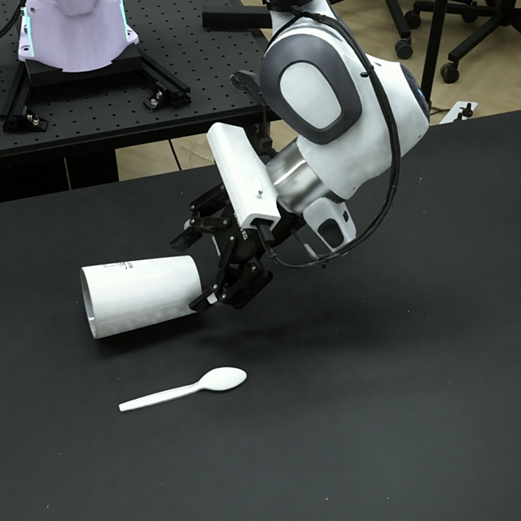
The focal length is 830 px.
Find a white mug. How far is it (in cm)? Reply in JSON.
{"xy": [106, 304], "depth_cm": 92.2}
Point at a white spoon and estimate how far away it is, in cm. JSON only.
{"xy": [212, 382], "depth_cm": 91.7}
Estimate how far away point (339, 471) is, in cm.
84.9
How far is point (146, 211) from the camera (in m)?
1.144
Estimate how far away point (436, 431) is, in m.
0.887
